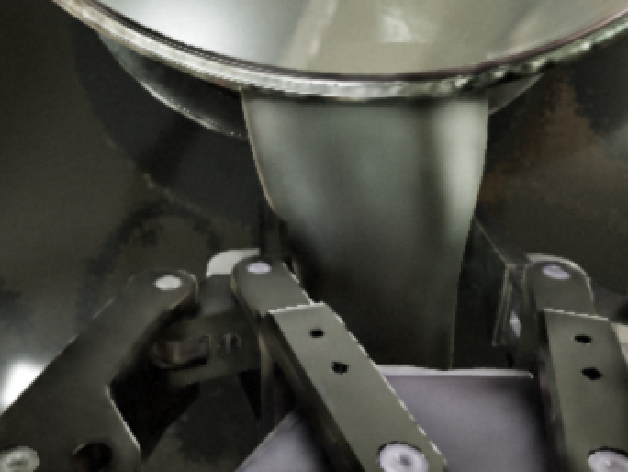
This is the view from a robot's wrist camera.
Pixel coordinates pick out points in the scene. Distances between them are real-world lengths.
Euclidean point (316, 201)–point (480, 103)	5.4cm
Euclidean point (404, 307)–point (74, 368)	7.5cm
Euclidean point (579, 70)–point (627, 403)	19.5cm
